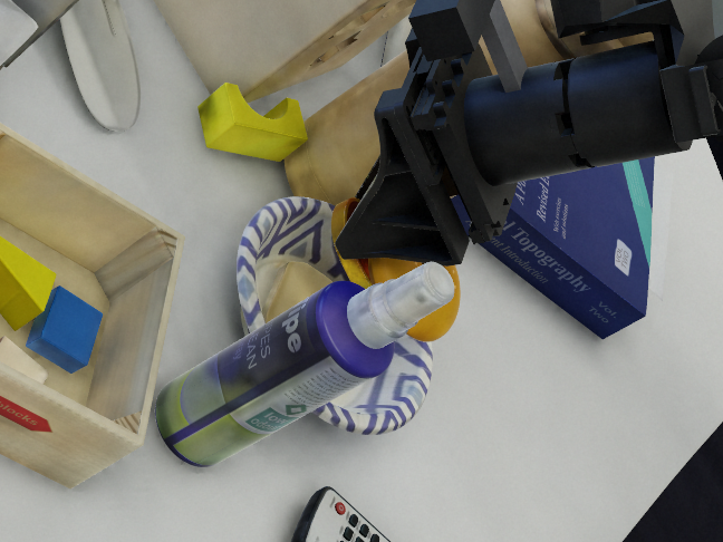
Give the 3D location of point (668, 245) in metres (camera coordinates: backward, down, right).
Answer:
(-1.371, -0.020, 0.246)

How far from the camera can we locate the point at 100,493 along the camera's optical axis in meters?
0.861

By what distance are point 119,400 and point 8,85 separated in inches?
8.08

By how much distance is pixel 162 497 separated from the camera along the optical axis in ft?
2.914

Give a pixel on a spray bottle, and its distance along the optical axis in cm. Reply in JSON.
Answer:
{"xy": [193, 404], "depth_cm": 88.4}

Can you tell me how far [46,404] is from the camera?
2.592ft

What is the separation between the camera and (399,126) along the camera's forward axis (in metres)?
0.853

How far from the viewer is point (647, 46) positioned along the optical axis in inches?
33.12

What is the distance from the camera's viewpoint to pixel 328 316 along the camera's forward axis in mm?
825

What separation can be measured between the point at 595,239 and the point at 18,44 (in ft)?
1.702

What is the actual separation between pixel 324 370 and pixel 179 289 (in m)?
0.162

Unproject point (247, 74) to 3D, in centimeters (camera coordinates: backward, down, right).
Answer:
(-103.4, -11.9, -6.9)

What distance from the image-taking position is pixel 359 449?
3.315 ft

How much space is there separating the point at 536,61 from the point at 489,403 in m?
0.263

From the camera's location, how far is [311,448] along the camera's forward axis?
3.222 ft

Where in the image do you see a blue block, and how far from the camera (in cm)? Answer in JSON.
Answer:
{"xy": [58, 341], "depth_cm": 85.7}

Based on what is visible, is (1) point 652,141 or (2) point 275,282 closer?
(1) point 652,141

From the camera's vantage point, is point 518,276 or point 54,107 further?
point 518,276

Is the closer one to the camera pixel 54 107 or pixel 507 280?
pixel 54 107
